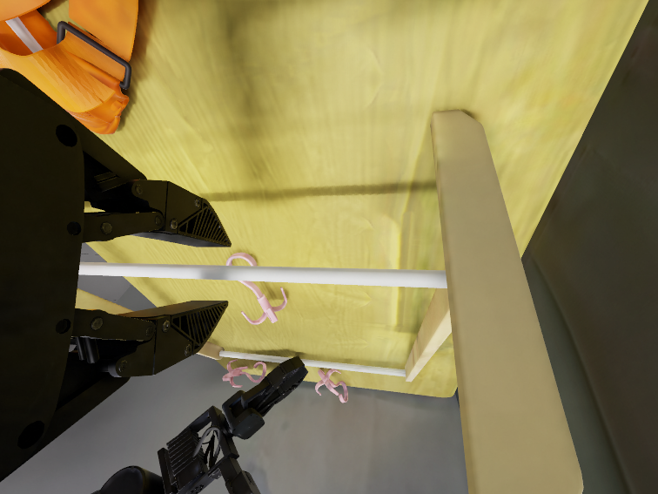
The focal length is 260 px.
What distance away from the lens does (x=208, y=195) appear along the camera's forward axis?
29.4 centimetres

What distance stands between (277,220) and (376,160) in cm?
13.5

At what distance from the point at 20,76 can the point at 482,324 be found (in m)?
0.174

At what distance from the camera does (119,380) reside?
0.101 metres

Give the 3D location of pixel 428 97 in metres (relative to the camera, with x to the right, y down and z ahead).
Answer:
(0.075, -0.113, 0.194)

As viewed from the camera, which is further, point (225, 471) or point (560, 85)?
point (225, 471)

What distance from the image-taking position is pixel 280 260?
13.99 inches

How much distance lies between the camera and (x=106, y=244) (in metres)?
0.392

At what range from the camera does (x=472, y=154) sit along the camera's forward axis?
0.543 ft

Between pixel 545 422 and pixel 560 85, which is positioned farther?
pixel 560 85

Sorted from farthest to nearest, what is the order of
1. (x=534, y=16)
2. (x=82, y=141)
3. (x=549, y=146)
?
(x=549, y=146) > (x=534, y=16) > (x=82, y=141)

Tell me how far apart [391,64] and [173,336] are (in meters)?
0.219

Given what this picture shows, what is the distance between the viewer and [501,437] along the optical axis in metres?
0.090

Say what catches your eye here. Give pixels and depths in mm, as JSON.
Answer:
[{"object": "pink hook", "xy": [229, 376], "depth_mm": 656}, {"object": "orange bag", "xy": [83, 92], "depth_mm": 187}, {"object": "wooden clothes rack", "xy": [512, 432], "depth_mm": 91}]

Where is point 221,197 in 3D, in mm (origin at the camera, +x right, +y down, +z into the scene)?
(-123, -57, 293)

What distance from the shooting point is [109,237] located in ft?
0.295

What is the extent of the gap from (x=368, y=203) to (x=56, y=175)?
0.773 ft

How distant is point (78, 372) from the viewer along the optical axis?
0.088 meters
